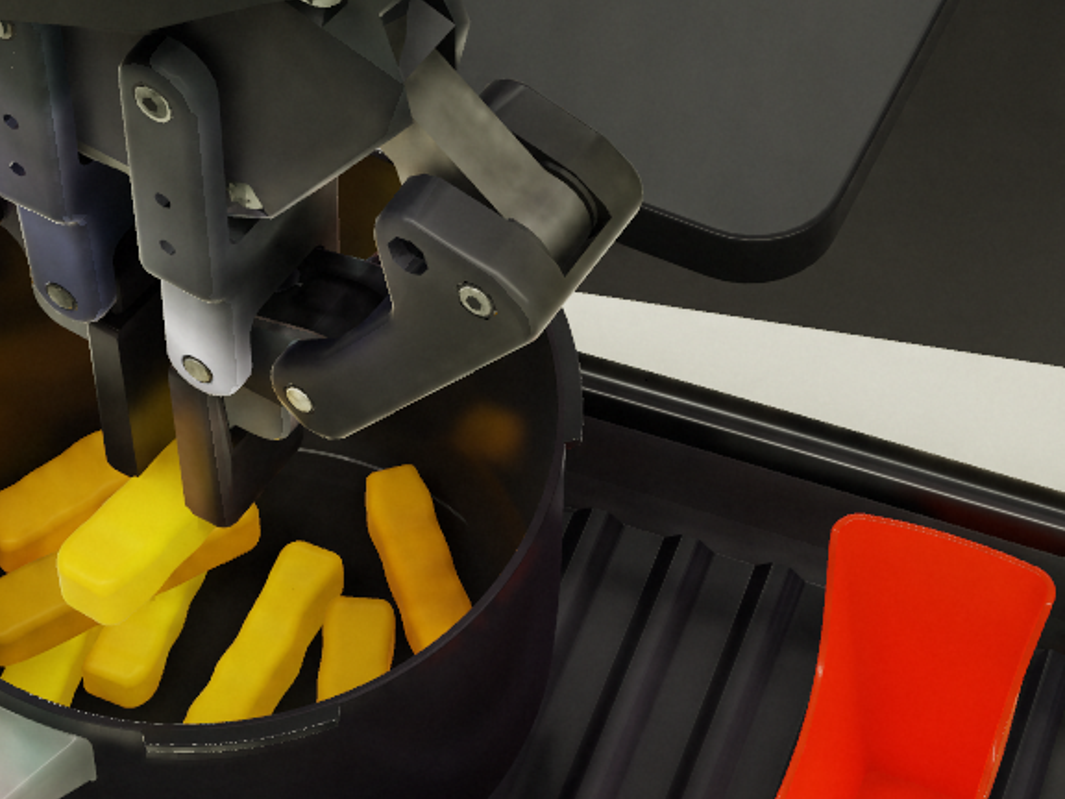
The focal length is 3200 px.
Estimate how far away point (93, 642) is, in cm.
56.9
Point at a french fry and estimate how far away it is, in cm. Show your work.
Pixel: (405, 572)
Opposite edges: (382, 567), (447, 544)
Size in pixels = sqrt((447 - 382)**2 + (567 - 544)**2) = 69 px
Real size ~ 1.3 cm
Distance = focal length * real size / size in pixels = 3200 * 1.3 / 69 = 60.3 cm
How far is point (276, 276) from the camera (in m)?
0.425
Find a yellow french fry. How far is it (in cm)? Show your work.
Pixel: (141, 529)
Opposite edges: (104, 503), (171, 573)
Size in pixels = sqrt((171 - 104)**2 + (573 - 503)**2) = 97 px
Real size ~ 1.4 cm
Distance = focal length * real size / size in pixels = 3200 * 1.4 / 97 = 46.2 cm
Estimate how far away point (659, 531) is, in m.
0.592
